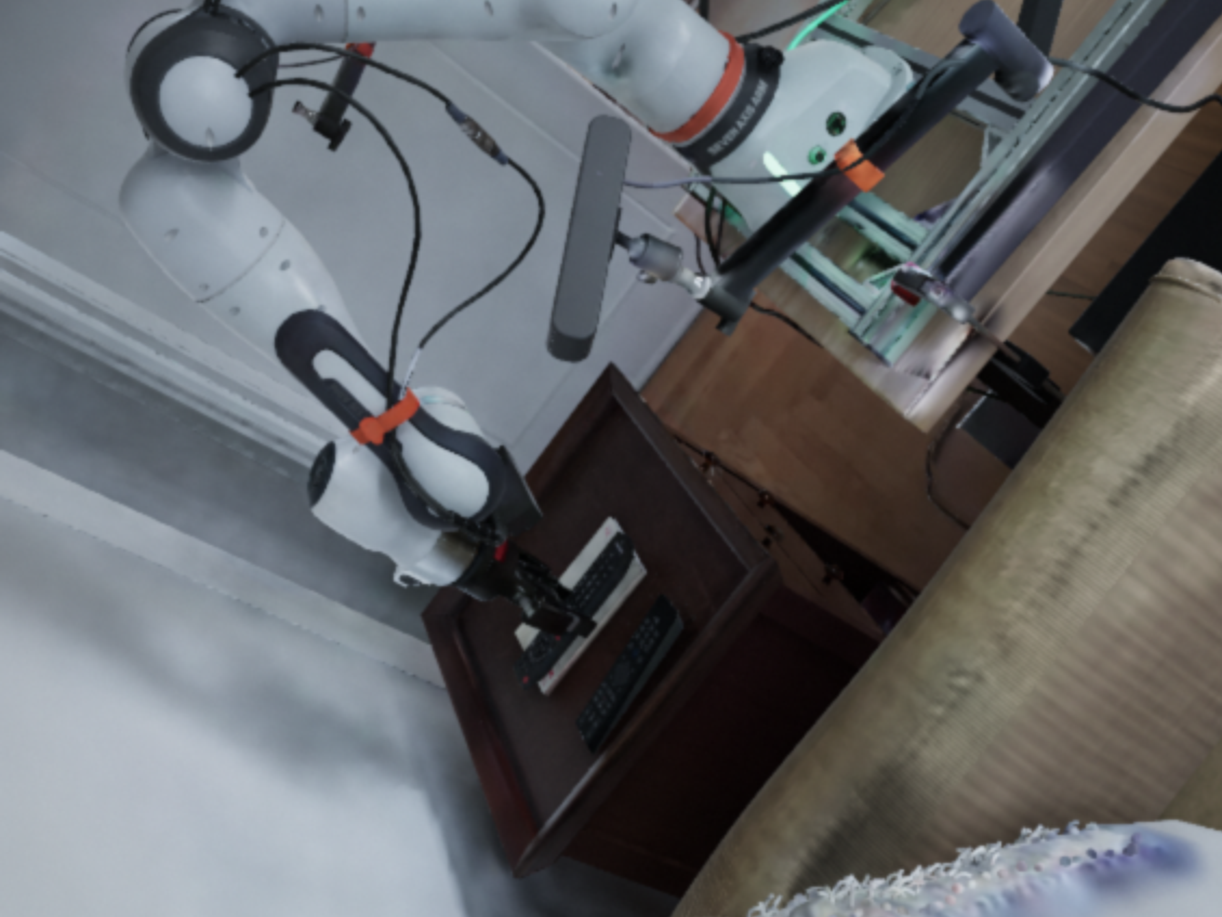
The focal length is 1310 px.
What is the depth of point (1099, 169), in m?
1.119
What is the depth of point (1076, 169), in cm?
111.1
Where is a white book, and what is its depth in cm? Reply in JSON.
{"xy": [554, 678], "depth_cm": 148.1}
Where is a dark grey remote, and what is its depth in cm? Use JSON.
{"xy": [656, 626], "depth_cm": 135.2}
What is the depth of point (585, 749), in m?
1.394
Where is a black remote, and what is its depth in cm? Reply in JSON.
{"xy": [591, 582], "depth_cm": 146.5}
